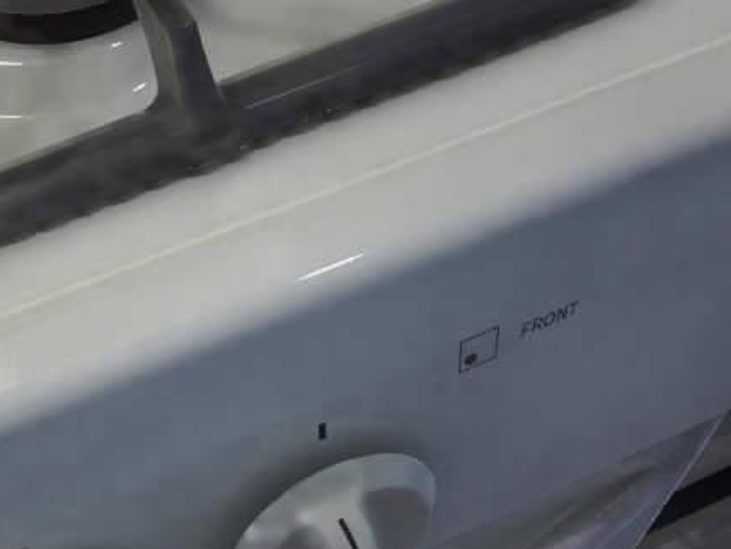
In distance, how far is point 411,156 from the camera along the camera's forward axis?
25.3 centimetres

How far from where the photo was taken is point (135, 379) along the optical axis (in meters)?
0.213

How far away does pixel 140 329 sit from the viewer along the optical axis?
215 mm

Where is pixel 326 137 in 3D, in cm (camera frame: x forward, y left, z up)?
(25.7, 1.0, 3.2)

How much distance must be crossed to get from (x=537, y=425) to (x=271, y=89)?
0.388ft

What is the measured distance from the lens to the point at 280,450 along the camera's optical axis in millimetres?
248

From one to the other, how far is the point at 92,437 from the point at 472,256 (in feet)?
0.299

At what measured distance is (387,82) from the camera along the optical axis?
262 mm

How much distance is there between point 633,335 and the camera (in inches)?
11.51

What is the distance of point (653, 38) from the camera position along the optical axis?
0.929 feet

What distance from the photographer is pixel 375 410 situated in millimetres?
256

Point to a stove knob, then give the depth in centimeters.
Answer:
(292, 548), 25.4 centimeters

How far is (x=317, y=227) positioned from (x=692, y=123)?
9.0 cm

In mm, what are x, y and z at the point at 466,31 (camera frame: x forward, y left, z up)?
(267, -23, 58)
